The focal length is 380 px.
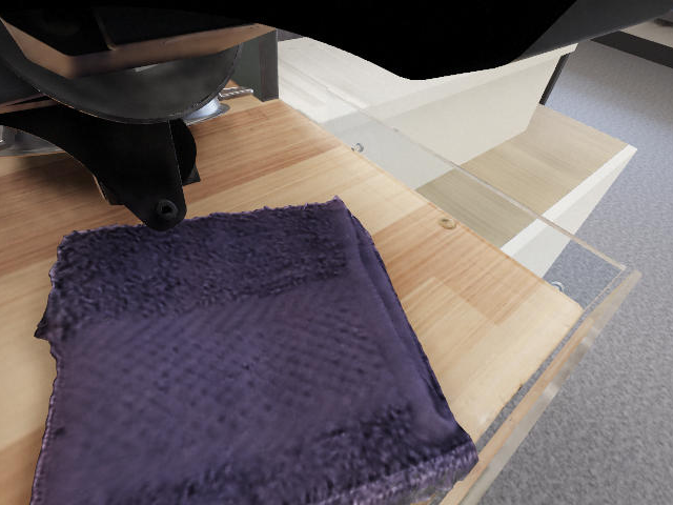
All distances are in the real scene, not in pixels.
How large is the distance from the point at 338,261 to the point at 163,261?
0.193 ft

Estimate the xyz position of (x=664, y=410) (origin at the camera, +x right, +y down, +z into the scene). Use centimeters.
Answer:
(67.2, 32.5, 74.7)

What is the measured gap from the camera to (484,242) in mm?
164

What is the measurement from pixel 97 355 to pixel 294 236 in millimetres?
70

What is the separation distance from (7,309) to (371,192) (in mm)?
142

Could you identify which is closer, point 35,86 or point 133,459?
point 35,86

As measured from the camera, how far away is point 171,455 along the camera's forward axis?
0.298ft

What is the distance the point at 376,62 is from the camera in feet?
0.053

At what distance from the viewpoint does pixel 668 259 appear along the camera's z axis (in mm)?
1068

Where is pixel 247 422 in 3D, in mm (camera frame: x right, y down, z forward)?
(-22, 43, 97)

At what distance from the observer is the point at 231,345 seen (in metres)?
0.111

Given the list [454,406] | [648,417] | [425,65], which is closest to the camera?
[425,65]

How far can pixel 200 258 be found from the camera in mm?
132

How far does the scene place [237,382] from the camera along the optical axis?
0.103 metres

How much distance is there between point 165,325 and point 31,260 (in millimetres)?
65

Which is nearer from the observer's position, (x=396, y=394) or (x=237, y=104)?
(x=396, y=394)

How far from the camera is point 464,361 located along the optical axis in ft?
0.404
